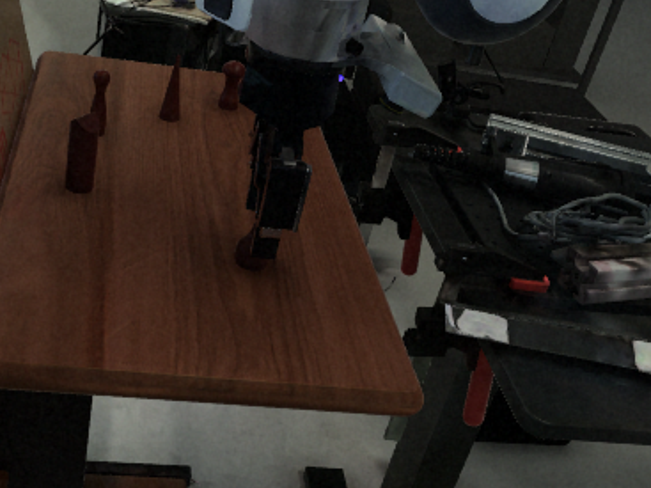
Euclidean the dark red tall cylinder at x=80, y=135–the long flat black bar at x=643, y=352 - 20.6 inches
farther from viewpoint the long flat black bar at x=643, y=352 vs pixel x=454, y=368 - pixel x=454, y=368
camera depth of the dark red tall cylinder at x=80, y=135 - 29.9 inches
